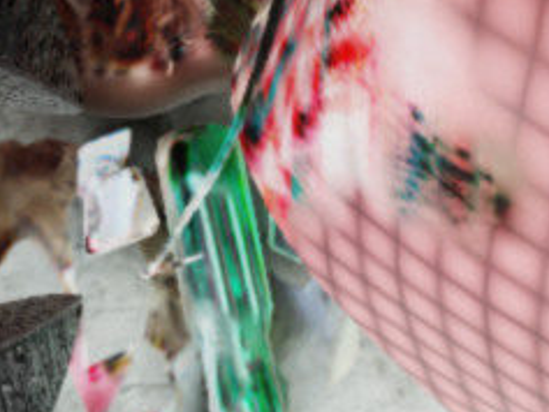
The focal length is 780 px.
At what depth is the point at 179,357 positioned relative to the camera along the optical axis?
253mm

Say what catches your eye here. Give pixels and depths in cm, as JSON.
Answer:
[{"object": "green screwdriver", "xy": [211, 297], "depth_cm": 23.3}, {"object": "small off-white scrap", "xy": [121, 207], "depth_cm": 23.7}]

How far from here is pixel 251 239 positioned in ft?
0.788

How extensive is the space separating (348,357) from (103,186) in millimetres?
99

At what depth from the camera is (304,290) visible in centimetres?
26.5

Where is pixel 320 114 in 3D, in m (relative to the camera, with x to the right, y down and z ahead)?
(0.009, -0.017, 0.140)

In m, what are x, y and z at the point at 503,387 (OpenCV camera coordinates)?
(0.039, 0.031, 0.128)

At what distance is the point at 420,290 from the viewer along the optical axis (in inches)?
5.12

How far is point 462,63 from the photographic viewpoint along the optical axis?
108 millimetres

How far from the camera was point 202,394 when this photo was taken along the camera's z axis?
25.3cm

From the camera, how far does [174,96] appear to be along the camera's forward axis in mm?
251

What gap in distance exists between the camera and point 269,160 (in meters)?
0.157

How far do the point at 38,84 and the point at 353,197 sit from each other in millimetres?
69
